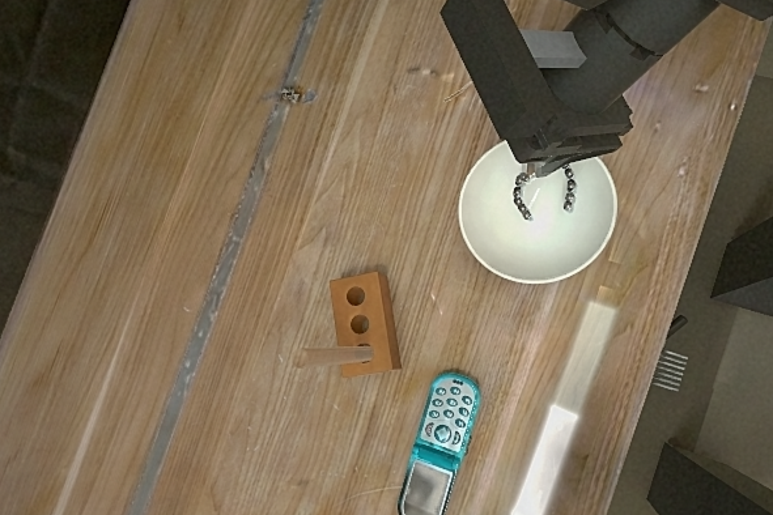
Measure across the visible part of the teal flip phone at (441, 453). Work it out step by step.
True size ≈ 5.0 cm
Edges: (413, 446), (463, 460)
Size in the image = √((463 - 413)² + (460 - 446)²) = 52 px
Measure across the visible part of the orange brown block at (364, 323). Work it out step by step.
True size ≈ 9.9 cm
Edges: (357, 275), (372, 373)
Size in the image = √((372 - 357)² + (373 - 275)²) = 99 px
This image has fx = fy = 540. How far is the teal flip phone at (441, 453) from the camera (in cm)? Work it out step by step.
Depth = focal length × true size / size in the image = 540 × 5.0 / 52 = 51.9 cm
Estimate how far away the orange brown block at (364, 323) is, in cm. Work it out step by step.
Depth = focal length × true size / size in the image = 540 × 9.9 / 99 = 54.0 cm
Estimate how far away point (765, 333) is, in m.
1.268
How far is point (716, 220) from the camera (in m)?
1.323
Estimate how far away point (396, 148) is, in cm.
59.7
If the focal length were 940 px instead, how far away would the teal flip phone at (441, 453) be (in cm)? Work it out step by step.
Depth = focal length × true size / size in the image = 940 × 5.0 / 52 = 90.4 cm
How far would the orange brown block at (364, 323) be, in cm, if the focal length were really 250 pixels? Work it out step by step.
Depth = focal length × true size / size in the image = 250 × 9.9 / 99 = 25.0 cm
